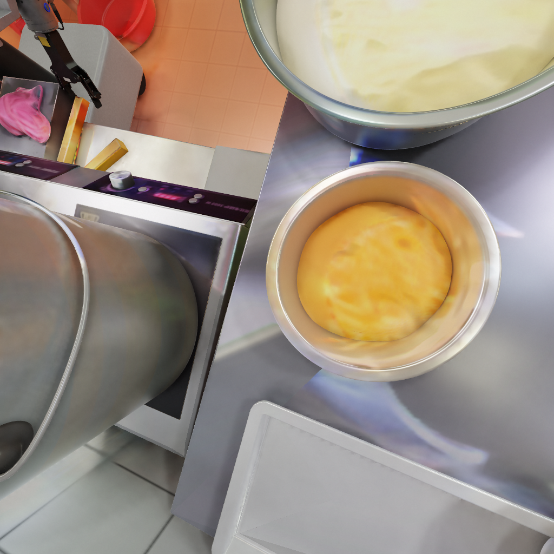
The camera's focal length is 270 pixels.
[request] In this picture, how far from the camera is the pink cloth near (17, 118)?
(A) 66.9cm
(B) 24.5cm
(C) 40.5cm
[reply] (A)
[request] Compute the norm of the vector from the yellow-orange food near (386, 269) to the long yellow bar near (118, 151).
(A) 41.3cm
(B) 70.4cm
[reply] (B)
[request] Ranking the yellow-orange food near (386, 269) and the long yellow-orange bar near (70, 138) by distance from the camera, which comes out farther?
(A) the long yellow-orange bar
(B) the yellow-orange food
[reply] (A)
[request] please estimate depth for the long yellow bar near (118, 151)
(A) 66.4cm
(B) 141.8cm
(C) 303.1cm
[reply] (A)
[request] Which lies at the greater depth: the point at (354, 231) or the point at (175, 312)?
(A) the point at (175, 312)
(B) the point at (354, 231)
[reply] (A)
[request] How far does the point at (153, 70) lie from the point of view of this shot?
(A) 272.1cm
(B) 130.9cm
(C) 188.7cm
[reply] (B)
